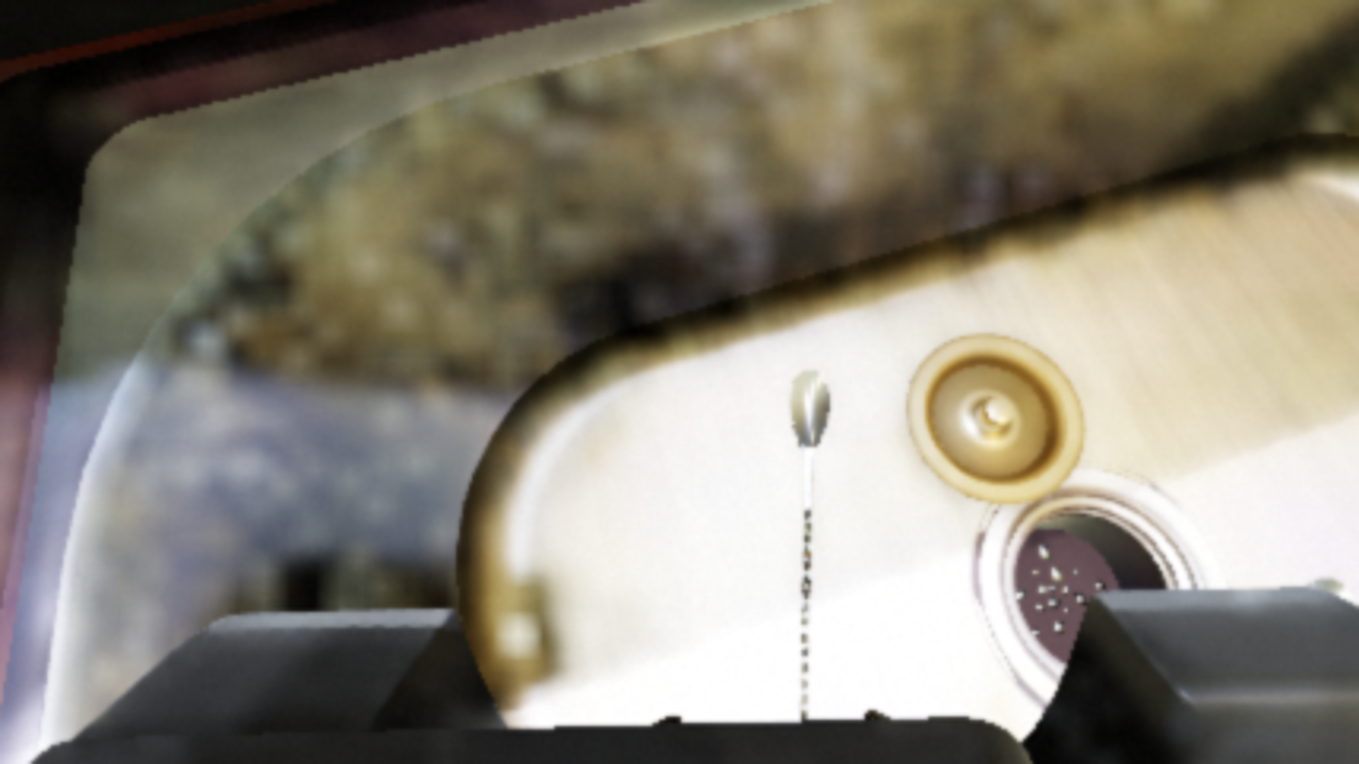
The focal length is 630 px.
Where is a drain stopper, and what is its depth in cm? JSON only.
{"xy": [983, 429], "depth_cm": 29.5}
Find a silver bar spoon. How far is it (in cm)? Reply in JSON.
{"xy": [809, 401], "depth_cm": 30.6}
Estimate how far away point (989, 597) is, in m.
0.272
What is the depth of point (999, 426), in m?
0.285
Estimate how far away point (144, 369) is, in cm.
14.1
